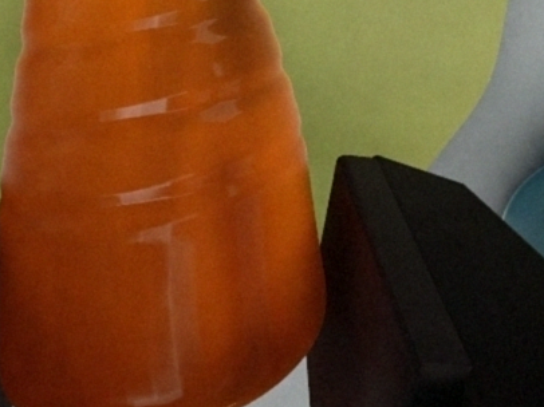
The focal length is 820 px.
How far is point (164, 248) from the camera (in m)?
0.06
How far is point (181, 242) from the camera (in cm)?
6.1
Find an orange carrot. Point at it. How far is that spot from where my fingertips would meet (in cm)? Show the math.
Where the fingertips would meet: at (161, 279), depth ≈ 8.2 cm
Orange carrot: at (196, 305), depth ≈ 6.2 cm
Forward = object depth − fingertip depth = 6.2 − 8.2 = -2.0 cm
Right of the fingertips ≈ 0.3 cm
Down from the fingertips ≈ 0.0 cm
Distance = √(forward² + right² + down²) = √((-2.0)² + 0.3² + 0.0²) = 2.0 cm
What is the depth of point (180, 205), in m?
0.06
